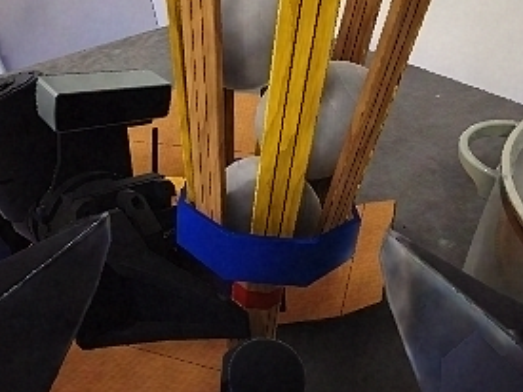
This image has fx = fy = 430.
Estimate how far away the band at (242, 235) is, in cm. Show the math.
Actual size ≈ 5.9 cm
Endpoints: (176, 226), (353, 250)
Apparent size = sqrt((353 - 176)^2 + (250 - 226)^2) = 179 px
Distance = focal length * actual size / apparent size = 430 * 5.9 / 179 = 14.2 cm
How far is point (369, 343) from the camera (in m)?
0.32
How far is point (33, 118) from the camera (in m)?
0.24
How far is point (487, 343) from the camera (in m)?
0.08
